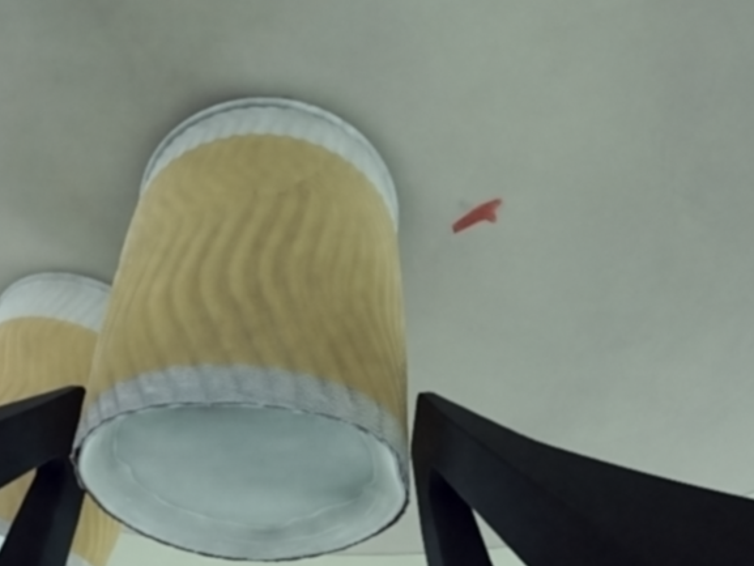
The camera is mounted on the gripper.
### How far must the fingertips go to be at the spot at column 188, row 68?
roughly 82 mm

